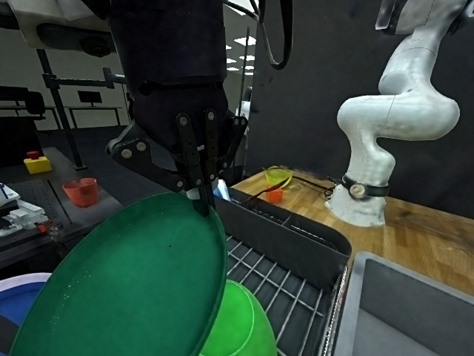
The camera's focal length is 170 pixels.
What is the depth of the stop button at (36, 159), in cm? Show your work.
True span ≈ 9.9 cm
Edges: (35, 151), (39, 172)
Span in the image = √((39 - 35)² + (172 - 151)²) = 21 px
Depth = focal length × true span / span in the image = 170 × 9.9 / 21 = 80.1 cm
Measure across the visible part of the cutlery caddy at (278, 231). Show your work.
True span ≈ 10.6 cm
Edges: (265, 255), (291, 211)
Span in the image = √((291 - 265)² + (255 - 211)²) = 51 px
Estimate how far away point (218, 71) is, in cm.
11.7
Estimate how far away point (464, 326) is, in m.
0.245
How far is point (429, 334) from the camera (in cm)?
27.3
